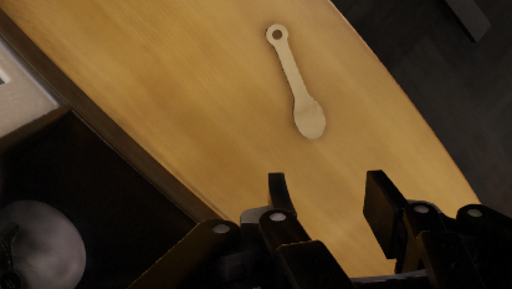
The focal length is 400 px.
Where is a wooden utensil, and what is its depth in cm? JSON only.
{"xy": [310, 113], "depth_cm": 50.9}
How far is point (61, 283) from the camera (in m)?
0.39
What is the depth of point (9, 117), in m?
0.32
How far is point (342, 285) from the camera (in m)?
0.08
